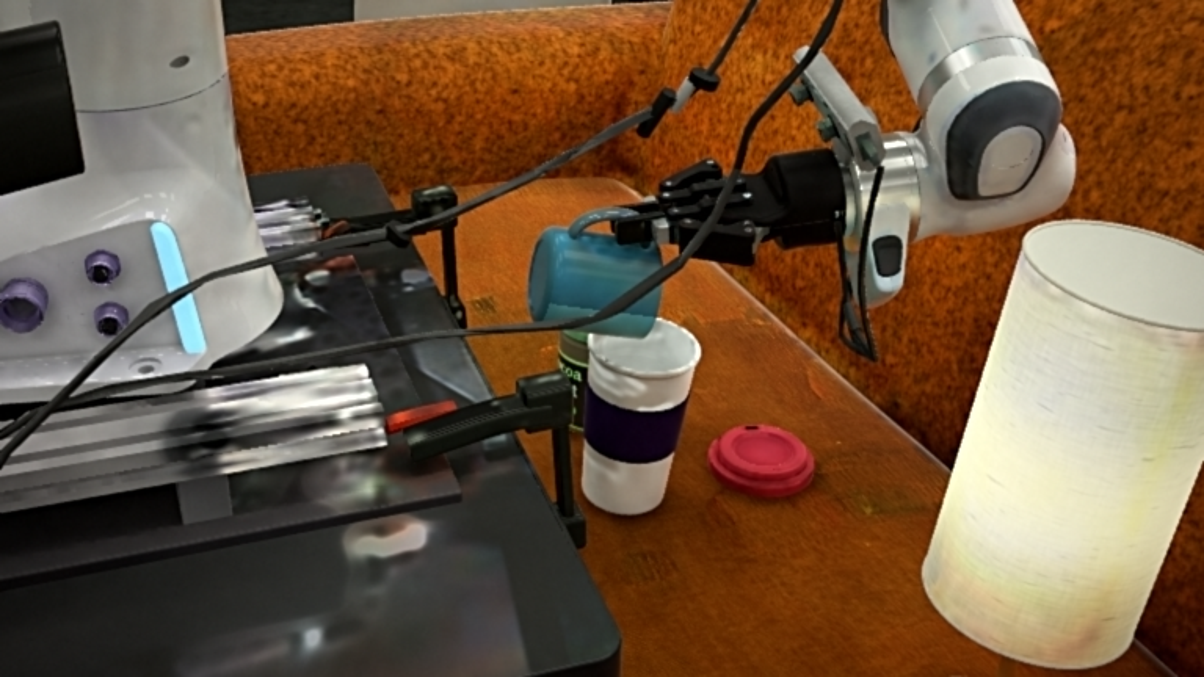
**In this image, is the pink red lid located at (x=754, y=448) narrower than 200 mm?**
Yes.

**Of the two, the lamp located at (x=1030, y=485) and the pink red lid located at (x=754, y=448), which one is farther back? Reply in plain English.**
Seen from the camera, of the lamp located at (x=1030, y=485) and the pink red lid located at (x=754, y=448) the further one is the pink red lid.

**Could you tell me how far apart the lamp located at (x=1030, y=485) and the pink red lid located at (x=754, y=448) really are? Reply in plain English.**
The distance from the lamp located at (x=1030, y=485) to the pink red lid located at (x=754, y=448) is 472 mm.

